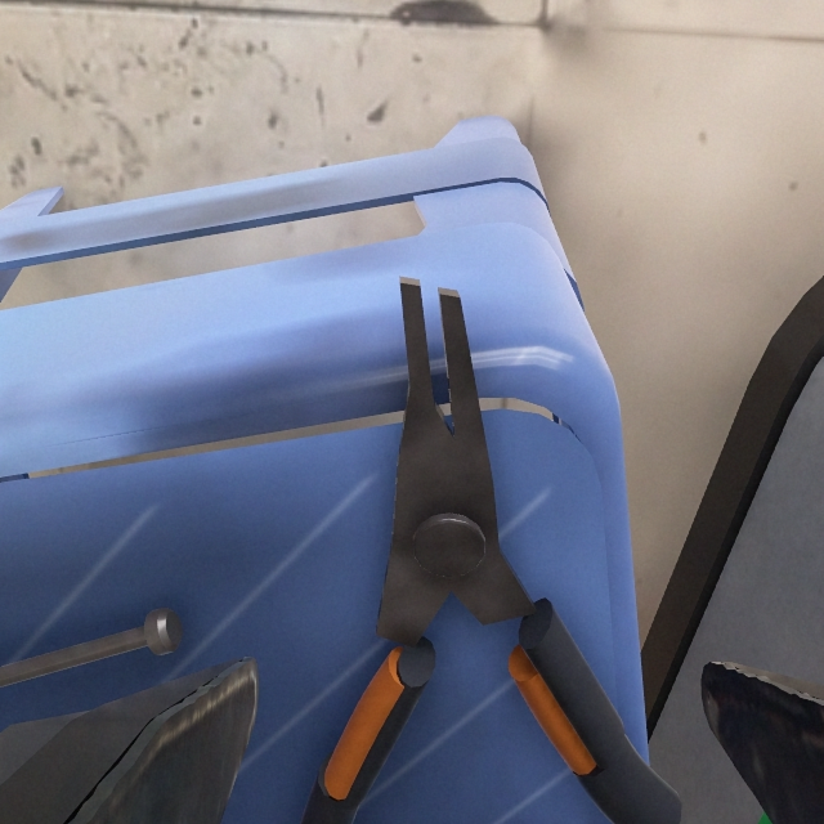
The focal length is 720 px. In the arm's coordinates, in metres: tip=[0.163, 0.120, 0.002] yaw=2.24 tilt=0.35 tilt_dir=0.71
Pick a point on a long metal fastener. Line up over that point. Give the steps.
Long metal fastener: pixel (157, 632)
Spot straight below the gripper: (461, 564)
Error right in the picture ≈ -0.053 m
Error up in the picture ≈ -0.014 m
Picture right, in the arm's axes = (cos(yaw), sin(yaw)) = (cos(2.24), sin(2.24)) = (-0.620, 0.784)
Picture up, in the arm's axes = (-sin(yaw), cos(yaw)) = (-0.784, -0.620)
Move = error right × picture right + error up × picture up = -0.053 × (-0.620, 0.784) + (-0.014) × (-0.784, -0.620) = (0.044, -0.033) m
New position = tip + move = (0.163, 0.120) + (0.044, -0.033) = (0.207, 0.087) m
Distance to move = √(0.044² + (-0.033)²) = 0.055 m
Already lined up (within 0.02 m)? 0.055 ≥ 0.02, so no
